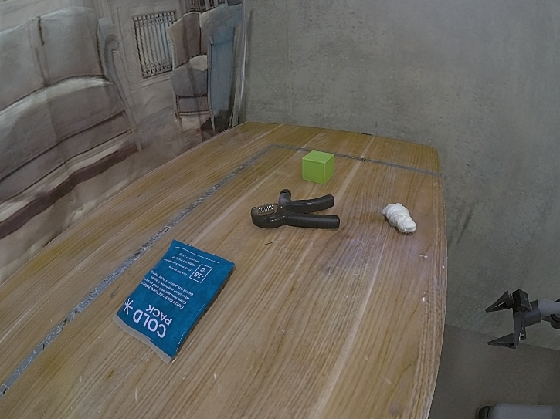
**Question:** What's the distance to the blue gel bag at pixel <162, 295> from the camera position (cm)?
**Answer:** 30.2 cm

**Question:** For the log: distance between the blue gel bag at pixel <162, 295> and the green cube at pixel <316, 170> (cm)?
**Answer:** 38.4 cm

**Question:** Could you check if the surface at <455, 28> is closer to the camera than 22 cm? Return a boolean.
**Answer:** false

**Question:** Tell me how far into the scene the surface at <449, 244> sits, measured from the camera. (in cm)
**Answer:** 86.4 cm

